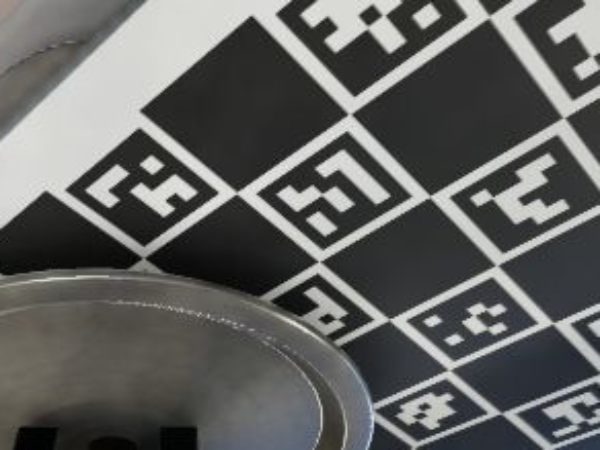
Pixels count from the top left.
The camera's distance to pixel <19, 411> comes out to 116 mm.
Looking through the camera, pixel <75, 146> is about 90 mm away.
Pixel <212, 200> sits 99 mm from the camera.
The estimated depth of pixel <243, 393> from the camera is 122 mm.
The depth of pixel <159, 247> is 105 mm.
Measured from the camera, pixel <389, 214> is 105 mm away.
In camera coordinates, pixel <342, 422> has a depth of 129 mm.
